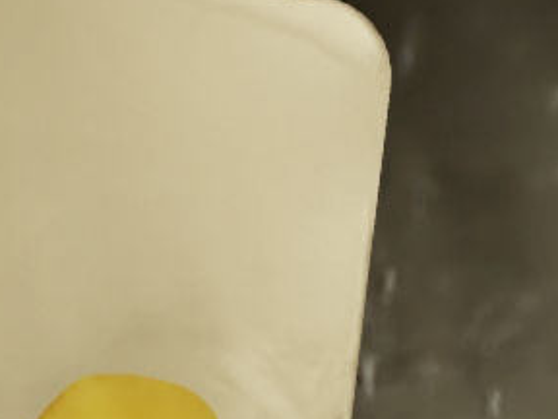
Find the real distance, not the image one, between pixel (126, 35) and pixel (45, 311). Round it. roughly 3 in
Depth to pixel (258, 222), please. Round it. roughly 8 in
I'd like the distance from the camera to pixel (45, 311). Round it. roughly 7 in
Can you tell if pixel (312, 286) is more than 20 in away from the camera? Write 1 for yes and 0 for no. 0
What's the spatial distance between pixel (312, 286) and pixel (35, 299)? Round it. roughly 3 in
